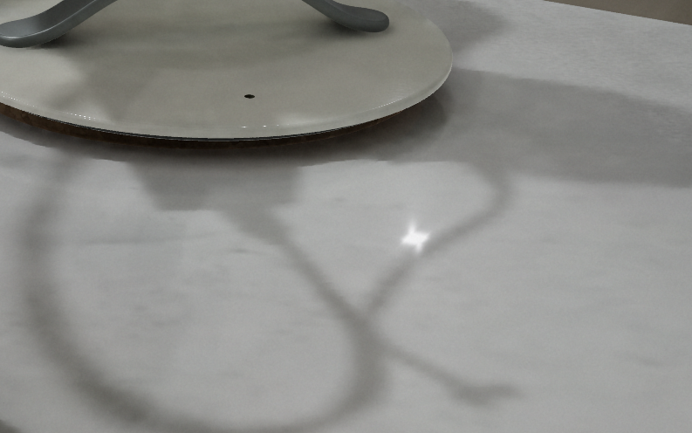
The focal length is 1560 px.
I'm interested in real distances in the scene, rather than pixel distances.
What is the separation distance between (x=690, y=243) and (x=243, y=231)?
0.464 ft

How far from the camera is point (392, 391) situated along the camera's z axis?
1.302 feet

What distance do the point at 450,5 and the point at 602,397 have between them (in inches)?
14.49

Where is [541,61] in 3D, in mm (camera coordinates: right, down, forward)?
(83, -66, 664)

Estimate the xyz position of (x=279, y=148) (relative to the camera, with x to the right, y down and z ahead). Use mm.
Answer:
(-23, -24, 551)

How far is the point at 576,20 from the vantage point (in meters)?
0.725

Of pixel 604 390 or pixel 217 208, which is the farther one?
pixel 217 208

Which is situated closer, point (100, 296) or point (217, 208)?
point (100, 296)

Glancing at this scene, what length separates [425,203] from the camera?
512 mm

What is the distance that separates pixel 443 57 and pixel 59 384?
0.266 m

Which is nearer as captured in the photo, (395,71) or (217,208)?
(217,208)

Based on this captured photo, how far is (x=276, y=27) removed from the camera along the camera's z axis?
24.71 inches

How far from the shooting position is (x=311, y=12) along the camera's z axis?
2.128ft

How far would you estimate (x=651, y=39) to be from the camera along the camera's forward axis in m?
0.703

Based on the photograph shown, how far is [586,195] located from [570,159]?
0.112ft

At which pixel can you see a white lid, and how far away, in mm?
(304,46), 609 mm

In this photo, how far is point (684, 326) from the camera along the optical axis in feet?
1.443

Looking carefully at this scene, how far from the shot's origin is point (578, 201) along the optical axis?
52.2 centimetres
